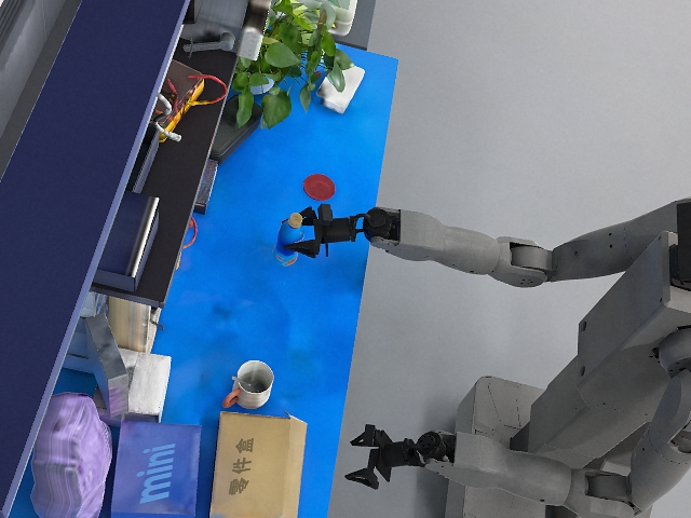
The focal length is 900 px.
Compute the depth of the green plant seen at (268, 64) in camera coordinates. About 2.32 m.
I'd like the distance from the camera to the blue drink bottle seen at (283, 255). About 2.15 m.
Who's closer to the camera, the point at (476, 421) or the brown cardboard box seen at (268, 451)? The brown cardboard box seen at (268, 451).
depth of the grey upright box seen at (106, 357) About 1.75 m.
